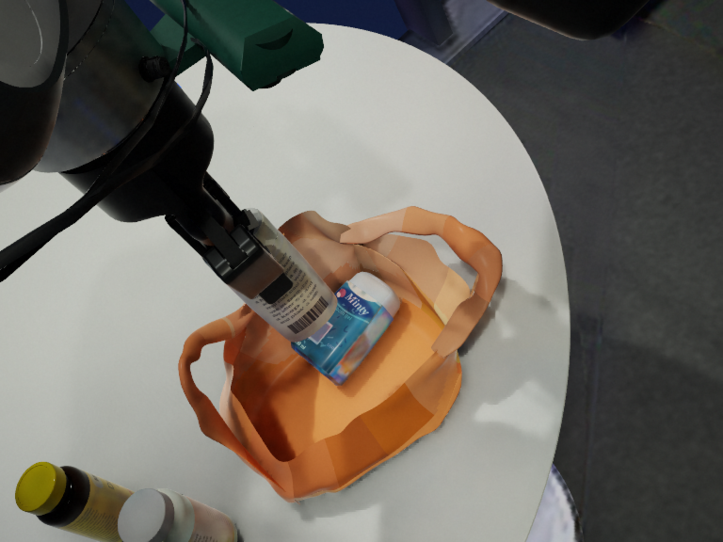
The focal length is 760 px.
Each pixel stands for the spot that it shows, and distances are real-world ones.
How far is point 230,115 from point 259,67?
572mm

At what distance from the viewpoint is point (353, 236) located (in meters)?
0.64

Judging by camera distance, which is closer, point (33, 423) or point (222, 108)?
point (33, 423)

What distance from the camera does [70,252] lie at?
887 mm

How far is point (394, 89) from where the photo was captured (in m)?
0.81

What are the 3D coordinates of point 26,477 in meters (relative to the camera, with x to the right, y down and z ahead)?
(-0.264, 0.163, 0.595)

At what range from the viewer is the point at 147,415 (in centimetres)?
72.1

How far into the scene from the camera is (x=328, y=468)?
0.57m

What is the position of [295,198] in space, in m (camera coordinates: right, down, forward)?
(-0.069, -0.076, 0.788)

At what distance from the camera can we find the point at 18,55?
0.768 feet

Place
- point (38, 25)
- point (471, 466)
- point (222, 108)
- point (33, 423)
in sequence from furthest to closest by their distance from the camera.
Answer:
point (222, 108)
point (33, 423)
point (471, 466)
point (38, 25)

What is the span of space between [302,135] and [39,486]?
1.447 feet

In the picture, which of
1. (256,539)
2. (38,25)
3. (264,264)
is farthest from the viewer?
(256,539)

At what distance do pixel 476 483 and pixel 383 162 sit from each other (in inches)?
13.39

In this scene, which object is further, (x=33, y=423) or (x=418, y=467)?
(x=33, y=423)

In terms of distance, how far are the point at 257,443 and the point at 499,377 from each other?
196 millimetres

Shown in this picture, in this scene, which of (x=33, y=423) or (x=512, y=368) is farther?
(x=33, y=423)

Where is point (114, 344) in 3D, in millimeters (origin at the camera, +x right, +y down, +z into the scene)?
(-256, 77, 784)

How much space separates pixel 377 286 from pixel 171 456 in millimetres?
246

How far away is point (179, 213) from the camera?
0.39m

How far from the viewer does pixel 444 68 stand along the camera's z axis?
2.615 feet

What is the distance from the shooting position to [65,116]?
0.32m

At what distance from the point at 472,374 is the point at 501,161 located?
21.4 centimetres
